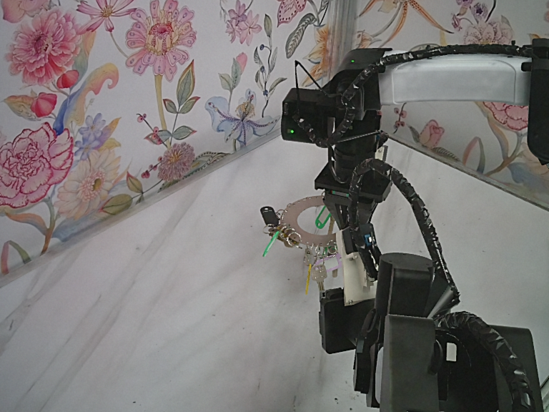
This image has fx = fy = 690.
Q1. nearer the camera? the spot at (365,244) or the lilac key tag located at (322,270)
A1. The spot at (365,244)

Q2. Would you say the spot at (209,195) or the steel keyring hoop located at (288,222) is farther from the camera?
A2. The spot at (209,195)

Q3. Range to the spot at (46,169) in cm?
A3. 110.4 cm

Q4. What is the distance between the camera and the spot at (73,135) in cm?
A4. 111.5 cm

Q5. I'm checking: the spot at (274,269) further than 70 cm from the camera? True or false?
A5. True

